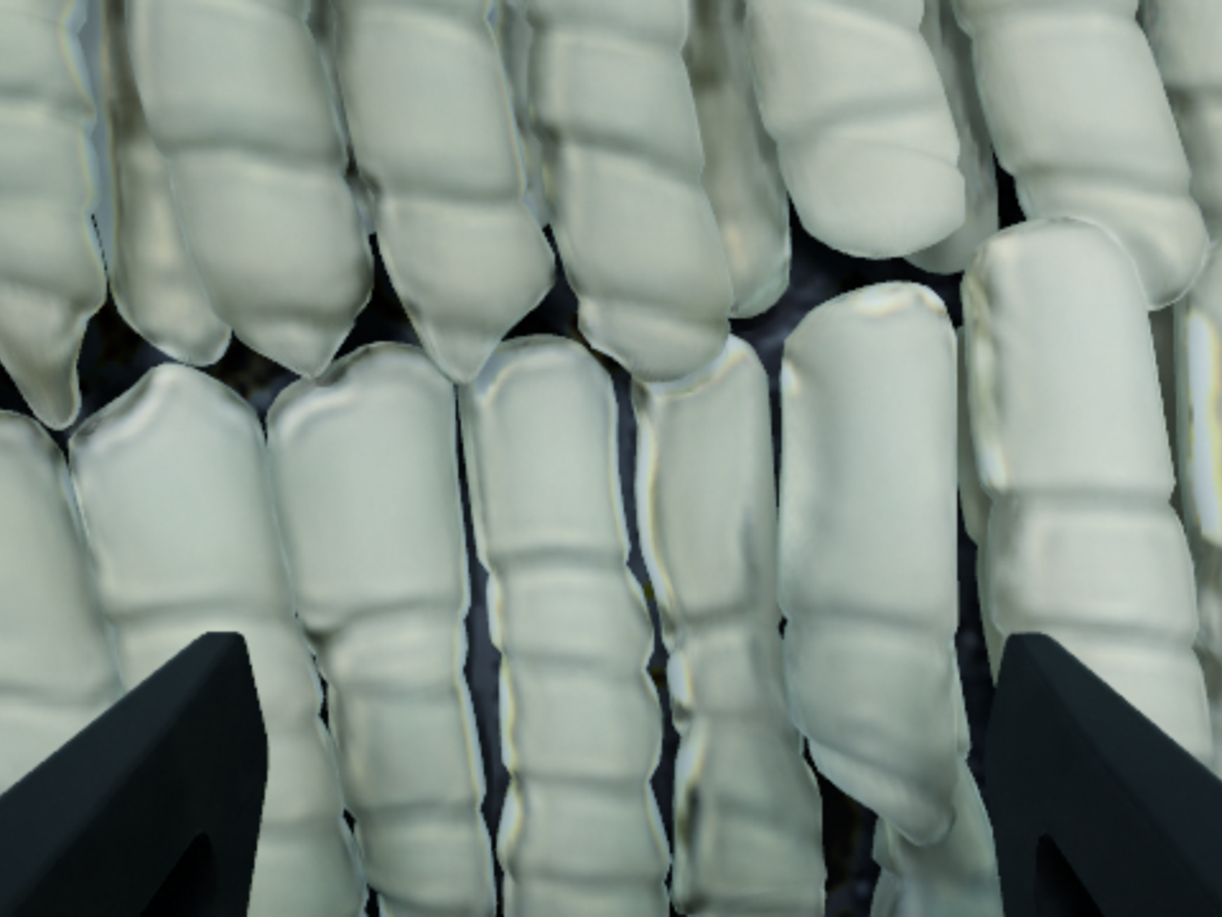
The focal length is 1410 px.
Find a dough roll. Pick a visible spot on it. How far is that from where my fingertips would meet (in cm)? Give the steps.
Where the fingertips would meet: pixel (626, 691), depth ≈ 11.0 cm
Dough roll: pixel (877, 503), depth ≈ 16.5 cm
Ahead = object depth - fingertip depth = 16.5 - 11.0 = 5.5 cm
Right of the fingertips ≈ 2.9 cm
Down from the fingertips ≈ -1.3 cm
Total distance = √(ahead² + right² + down²) = √(5.5² + 2.9² + (-1.3)²) = 6.4 cm
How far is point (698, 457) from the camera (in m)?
0.184
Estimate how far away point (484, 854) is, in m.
0.183
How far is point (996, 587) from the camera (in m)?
0.170
